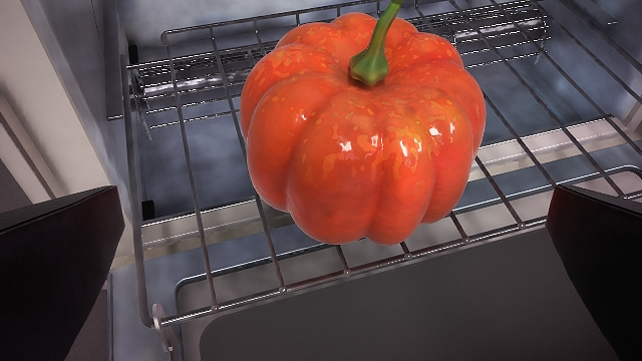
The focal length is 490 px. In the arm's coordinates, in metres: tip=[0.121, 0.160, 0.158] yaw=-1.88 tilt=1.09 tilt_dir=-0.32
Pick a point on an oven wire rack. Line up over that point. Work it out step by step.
Oven wire rack: pixel (407, 256)
Where the gripper would land: below the image
Gap right in the image ≈ 0.028 m
Gap up in the image ≈ 0.031 m
Image right, in the arm's axes = (cos(yaw), sin(yaw)) = (cos(-1.88), sin(-1.88)) = (-0.304, -0.953)
Image up, in the arm's axes = (-sin(yaw), cos(yaw)) = (0.953, -0.304)
Move = gap right × image right + gap up × image up = 0.028 × (-0.304, -0.953) + 0.031 × (0.953, -0.304) = (0.021, -0.036) m
Target = tip + move = (0.121, 0.160) + (0.021, -0.036) = (0.142, 0.124) m
Length of the move = √(0.021² + (-0.036)²) = 0.042 m
Lined up before moving (within 0.02 m)? 0.042 ≥ 0.02, so no
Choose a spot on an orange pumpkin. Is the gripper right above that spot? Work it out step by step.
Orange pumpkin: pixel (346, 162)
Where the gripper would land: below the image
Gap right in the image ≈ 0.005 m
Gap up in the image ≈ 0.032 m
Image right, in the arm's axes = (cos(yaw), sin(yaw)) = (cos(-1.88), sin(-1.88)) = (-0.304, -0.953)
Image up, in the arm's axes = (-sin(yaw), cos(yaw)) = (0.953, -0.304)
Move = gap right × image right + gap up × image up = 0.005 × (-0.304, -0.953) + 0.032 × (0.953, -0.304) = (0.029, -0.014) m
Target = tip + move = (0.121, 0.160) + (0.029, -0.014) = (0.150, 0.146) m
Length of the move = √(0.029² + (-0.014)²) = 0.032 m
Lined up (within 0.02 m)? 0.032 ≥ 0.02, so no
